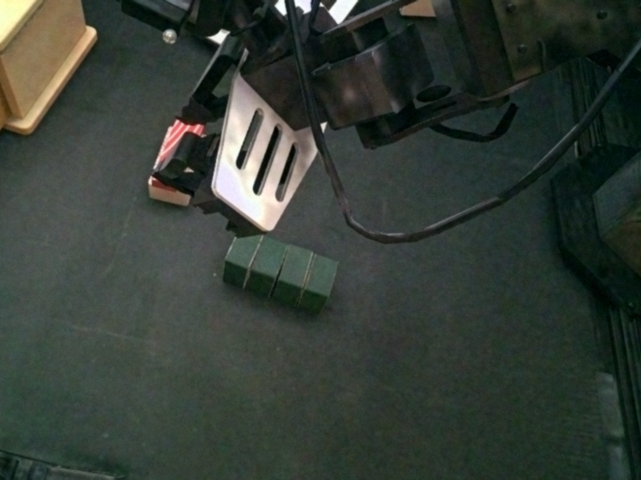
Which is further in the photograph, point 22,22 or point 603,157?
point 603,157

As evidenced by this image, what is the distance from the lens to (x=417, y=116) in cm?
27.3

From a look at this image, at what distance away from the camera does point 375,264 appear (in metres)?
0.549

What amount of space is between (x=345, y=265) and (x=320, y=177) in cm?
10.0

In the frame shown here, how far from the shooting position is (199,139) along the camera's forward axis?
32.4 centimetres

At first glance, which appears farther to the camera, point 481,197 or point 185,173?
point 481,197

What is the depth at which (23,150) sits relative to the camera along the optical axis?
53.5 cm

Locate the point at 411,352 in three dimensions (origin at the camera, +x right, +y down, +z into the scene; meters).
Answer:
(0.078, 0.097, 0.512)

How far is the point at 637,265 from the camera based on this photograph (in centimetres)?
56.8

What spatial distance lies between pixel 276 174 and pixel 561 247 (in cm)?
37.0

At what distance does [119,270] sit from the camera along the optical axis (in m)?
0.495

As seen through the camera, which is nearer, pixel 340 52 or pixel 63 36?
pixel 340 52

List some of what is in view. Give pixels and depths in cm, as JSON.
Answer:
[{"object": "green sushi slice", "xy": [270, 255], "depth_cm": 48.8}]

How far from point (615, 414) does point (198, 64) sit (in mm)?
527

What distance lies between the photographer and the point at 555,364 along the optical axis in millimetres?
535

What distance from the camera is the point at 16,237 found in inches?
19.35

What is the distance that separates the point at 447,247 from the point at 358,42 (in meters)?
0.353

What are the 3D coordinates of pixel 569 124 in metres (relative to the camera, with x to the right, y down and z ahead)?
(0.290, -0.135, 0.699)
